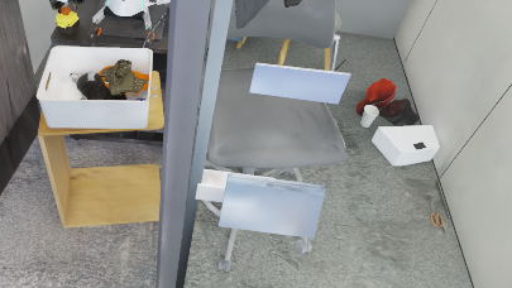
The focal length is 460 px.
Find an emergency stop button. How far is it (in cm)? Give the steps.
Pixel: (66, 18)
Endpoints: (56, 14), (76, 30)
Span in the image = sqrt((76 - 56)^2 + (30 - 14)^2) = 26 px
Real span: about 10.3 cm
Distance = focal length * real span / span in the image = 460 * 10.3 / 26 = 182.2 cm
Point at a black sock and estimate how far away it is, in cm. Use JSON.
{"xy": [87, 84], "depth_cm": 179.0}
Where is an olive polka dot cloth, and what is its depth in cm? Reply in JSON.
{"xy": [115, 84], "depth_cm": 172.6}
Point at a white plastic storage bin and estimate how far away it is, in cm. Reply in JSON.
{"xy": [68, 106], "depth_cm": 160.8}
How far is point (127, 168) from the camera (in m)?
2.382
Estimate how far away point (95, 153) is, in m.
2.452
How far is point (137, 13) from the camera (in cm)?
200.7
